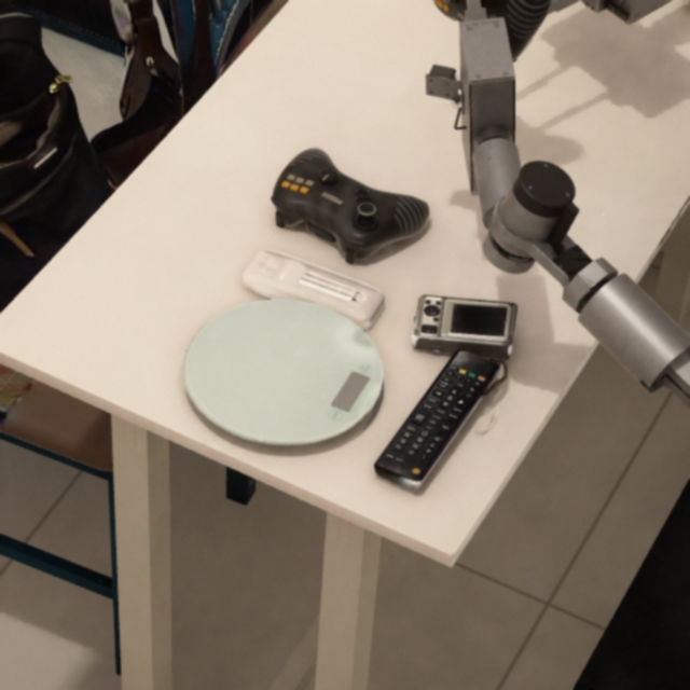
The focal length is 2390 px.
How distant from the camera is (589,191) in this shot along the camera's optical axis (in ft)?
8.105

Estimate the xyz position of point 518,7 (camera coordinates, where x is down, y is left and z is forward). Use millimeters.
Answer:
(-324, -166, 2290)

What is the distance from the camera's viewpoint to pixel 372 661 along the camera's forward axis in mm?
3014

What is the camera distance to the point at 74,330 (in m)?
2.284

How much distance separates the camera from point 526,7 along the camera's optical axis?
2.286m

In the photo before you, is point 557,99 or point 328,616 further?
point 557,99

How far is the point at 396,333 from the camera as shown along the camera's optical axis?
2.312 metres

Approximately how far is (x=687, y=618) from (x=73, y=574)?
2.429 ft

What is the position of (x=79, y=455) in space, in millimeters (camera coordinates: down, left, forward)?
(122, 294, 2642)

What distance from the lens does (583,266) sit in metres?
2.114

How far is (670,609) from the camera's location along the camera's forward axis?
8.737 ft

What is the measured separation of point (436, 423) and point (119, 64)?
1.687m

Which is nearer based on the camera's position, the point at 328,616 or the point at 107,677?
the point at 328,616

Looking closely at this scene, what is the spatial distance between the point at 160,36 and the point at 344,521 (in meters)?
0.989

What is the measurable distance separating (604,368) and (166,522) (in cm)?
105.5

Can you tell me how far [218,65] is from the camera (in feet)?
9.543

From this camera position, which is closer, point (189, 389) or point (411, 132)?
point (189, 389)
